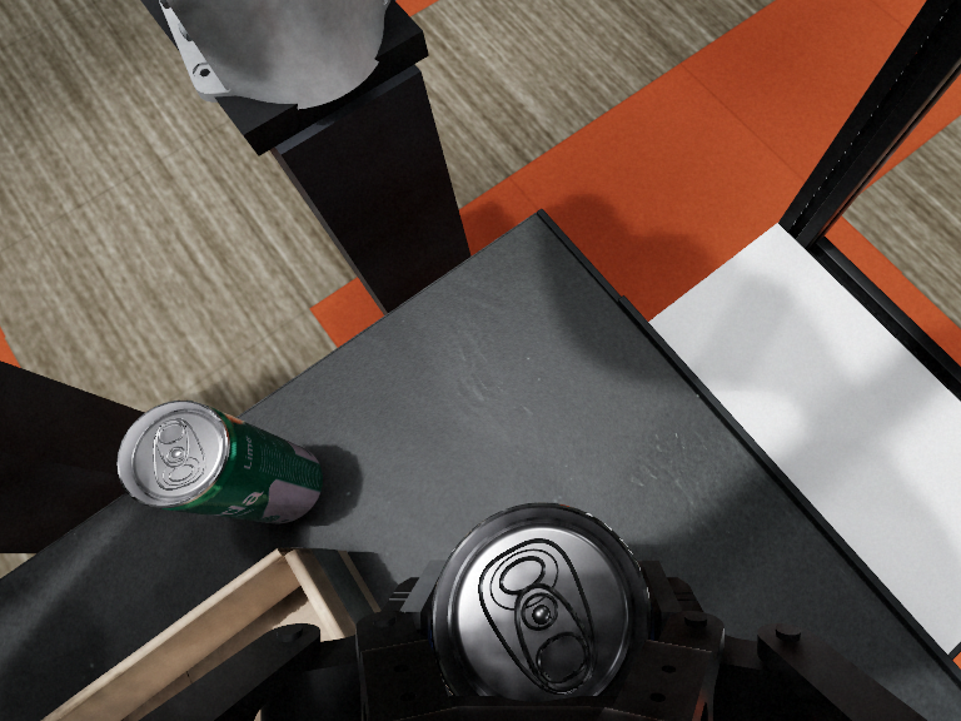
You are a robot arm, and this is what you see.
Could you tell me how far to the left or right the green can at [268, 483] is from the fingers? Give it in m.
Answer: 0.156 m left
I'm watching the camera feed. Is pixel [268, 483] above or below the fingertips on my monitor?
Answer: above
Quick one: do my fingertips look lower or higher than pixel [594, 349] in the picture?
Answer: lower
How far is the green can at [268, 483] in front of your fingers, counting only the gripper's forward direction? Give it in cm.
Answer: 16.0 cm
